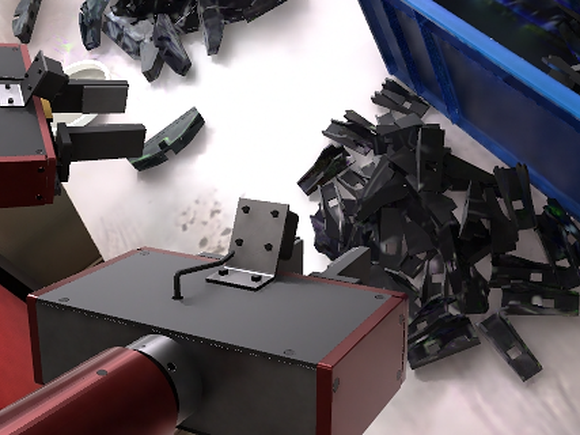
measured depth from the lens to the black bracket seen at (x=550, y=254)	50.1 centimeters
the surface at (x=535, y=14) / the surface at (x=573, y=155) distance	11.1 centimeters
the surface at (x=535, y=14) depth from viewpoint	51.2 centimeters
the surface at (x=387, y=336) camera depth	33.0 centimeters
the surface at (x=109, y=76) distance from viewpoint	75.6 centimeters
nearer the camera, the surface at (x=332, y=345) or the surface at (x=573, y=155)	the surface at (x=332, y=345)
